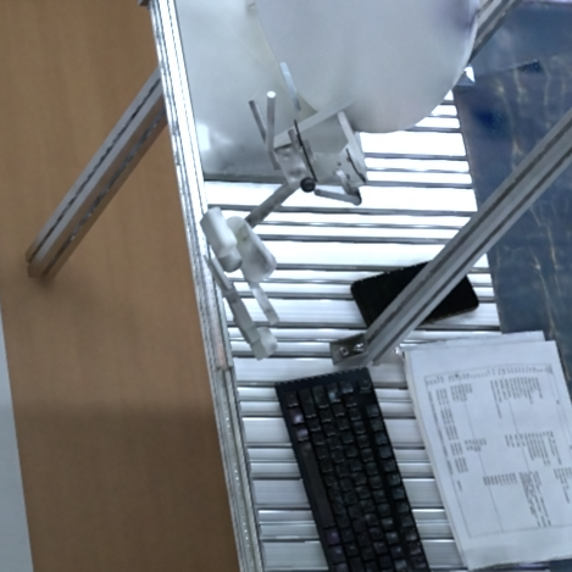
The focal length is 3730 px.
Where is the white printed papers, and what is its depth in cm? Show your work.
Pixel: (478, 446)
Edge pixels: (472, 338), (542, 560)
Size in pixels = √((542 − 472)² + (560 − 338)²) = 233 px
True size ≈ 30.0 cm
Depth = focal length × true size / size in pixels = 3730 × 30.0 / 233 = 480.3 cm
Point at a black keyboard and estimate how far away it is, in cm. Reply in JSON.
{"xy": [387, 539], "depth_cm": 443.5}
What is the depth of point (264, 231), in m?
4.584
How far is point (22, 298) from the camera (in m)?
5.277
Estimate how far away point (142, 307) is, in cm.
534.7
